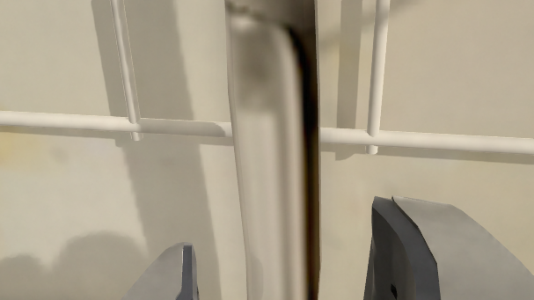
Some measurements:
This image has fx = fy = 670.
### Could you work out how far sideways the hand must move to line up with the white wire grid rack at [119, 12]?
36 mm to the left to line up with the white wire grid rack at [119, 12].

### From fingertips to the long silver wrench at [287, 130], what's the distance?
Around 25 mm to the long silver wrench at [287, 130].

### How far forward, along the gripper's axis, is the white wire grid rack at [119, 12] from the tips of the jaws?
Estimated 49 mm.

